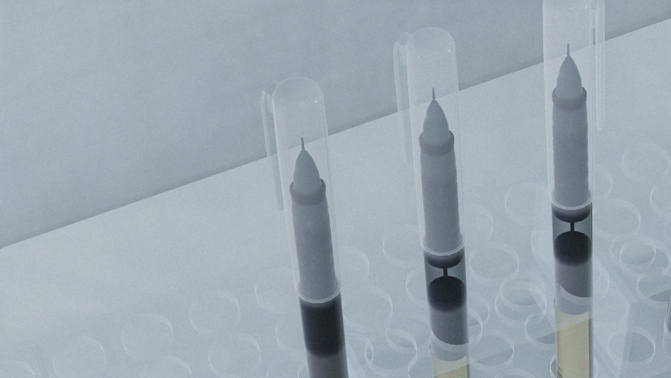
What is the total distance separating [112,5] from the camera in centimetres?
41.8

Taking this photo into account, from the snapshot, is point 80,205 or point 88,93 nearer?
point 88,93

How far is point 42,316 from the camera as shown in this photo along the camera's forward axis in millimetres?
445

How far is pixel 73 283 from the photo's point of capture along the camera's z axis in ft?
1.488

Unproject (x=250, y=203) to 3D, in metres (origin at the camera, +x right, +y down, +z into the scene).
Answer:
(-0.027, 0.005, 0.472)

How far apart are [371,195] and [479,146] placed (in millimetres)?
41

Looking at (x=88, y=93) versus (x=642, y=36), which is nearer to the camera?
(x=88, y=93)

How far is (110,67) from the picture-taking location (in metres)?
0.433

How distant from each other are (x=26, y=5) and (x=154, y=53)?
0.045m

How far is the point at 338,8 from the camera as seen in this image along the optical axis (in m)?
0.455

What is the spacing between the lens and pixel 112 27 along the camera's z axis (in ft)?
1.388

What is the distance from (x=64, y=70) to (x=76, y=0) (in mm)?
25

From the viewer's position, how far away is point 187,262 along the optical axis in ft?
1.499

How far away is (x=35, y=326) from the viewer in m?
0.443

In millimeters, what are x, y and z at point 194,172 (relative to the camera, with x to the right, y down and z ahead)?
(-45, -5, 479)

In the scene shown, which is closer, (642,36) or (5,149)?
(5,149)

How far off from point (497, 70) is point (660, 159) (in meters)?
0.065

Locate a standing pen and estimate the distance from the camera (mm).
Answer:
(319, 240), 322 mm
